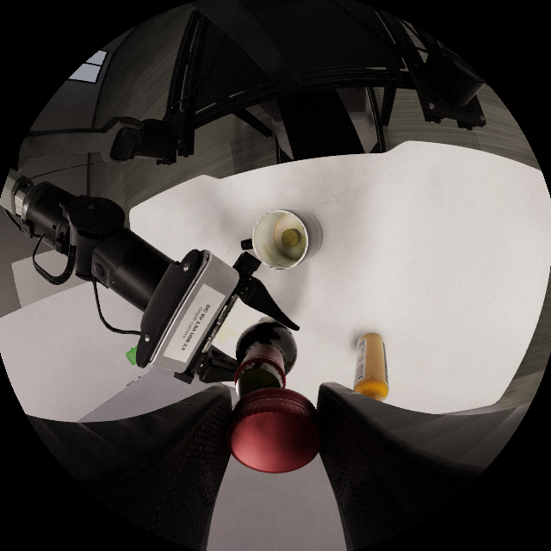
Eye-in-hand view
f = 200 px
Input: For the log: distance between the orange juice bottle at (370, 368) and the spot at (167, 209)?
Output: Just about 56.8 cm.
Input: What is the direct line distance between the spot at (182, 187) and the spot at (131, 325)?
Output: They're about 53.7 cm apart.
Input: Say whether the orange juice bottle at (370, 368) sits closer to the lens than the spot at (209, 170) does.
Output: yes
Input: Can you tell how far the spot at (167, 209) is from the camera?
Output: About 45.3 cm from the camera.
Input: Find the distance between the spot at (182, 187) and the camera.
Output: About 41.3 cm from the camera.
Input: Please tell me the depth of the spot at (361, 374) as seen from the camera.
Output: Close to 23.8 cm.
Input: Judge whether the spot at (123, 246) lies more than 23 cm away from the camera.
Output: no
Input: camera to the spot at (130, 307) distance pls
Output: About 58.9 cm.
